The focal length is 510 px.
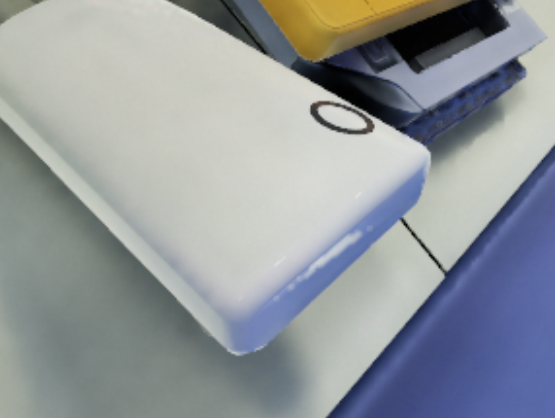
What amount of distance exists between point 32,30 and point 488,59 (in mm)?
161

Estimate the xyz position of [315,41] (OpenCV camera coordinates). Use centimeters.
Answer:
(1.1, -5.0, 14.6)

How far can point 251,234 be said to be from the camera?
90 mm

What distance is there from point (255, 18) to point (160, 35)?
1.92 inches

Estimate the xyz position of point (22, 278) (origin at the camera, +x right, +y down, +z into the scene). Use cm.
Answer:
(-6.5, 1.7, 13.3)

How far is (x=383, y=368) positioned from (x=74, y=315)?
0.108 metres

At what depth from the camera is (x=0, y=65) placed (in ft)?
0.406

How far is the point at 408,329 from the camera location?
0.204 meters

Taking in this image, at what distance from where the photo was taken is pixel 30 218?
0.455 ft

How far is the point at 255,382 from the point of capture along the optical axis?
0.146m

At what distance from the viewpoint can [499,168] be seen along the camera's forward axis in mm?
221

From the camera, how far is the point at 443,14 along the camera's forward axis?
212mm

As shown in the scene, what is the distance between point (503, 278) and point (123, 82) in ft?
0.458

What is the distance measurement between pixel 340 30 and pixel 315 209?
0.248 feet

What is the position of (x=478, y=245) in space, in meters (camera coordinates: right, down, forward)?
(0.092, 0.016, 0.234)

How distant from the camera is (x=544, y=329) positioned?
0.421ft

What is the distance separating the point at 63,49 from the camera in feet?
0.399

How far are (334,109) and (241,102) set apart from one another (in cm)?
2.2
